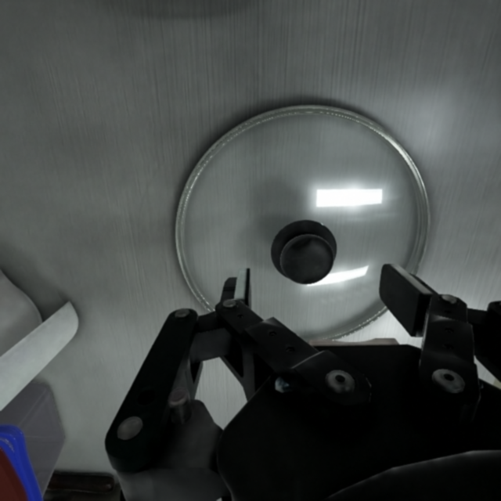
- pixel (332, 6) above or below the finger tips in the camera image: Above.
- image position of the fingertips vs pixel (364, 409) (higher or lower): Higher.
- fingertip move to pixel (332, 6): Right by 0.025 m, up by 0.171 m, forward by 0.121 m.
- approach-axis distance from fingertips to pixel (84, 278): 0.125 m.
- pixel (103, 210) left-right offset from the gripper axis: Left by 0.184 m.
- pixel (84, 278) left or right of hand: Left.
